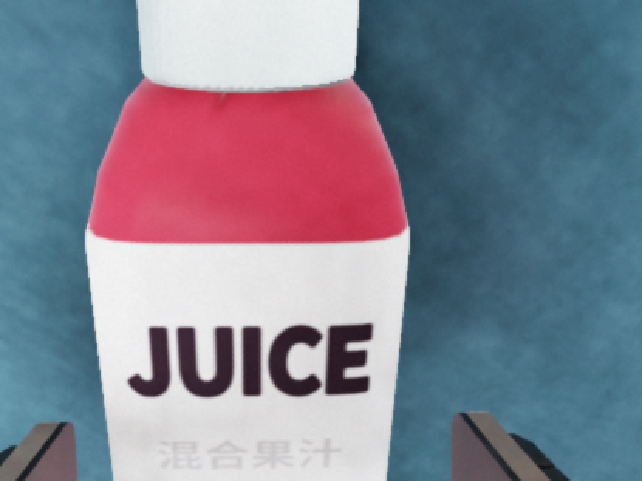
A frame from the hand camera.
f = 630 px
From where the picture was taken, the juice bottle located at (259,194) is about 97 mm away.
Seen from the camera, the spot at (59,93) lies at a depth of 141 mm.
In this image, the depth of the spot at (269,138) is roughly 97 mm.
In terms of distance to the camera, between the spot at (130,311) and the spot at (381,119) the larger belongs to the spot at (381,119).
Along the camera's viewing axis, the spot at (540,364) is 184 mm out.
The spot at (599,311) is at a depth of 179 mm.
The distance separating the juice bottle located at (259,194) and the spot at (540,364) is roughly 120 mm.
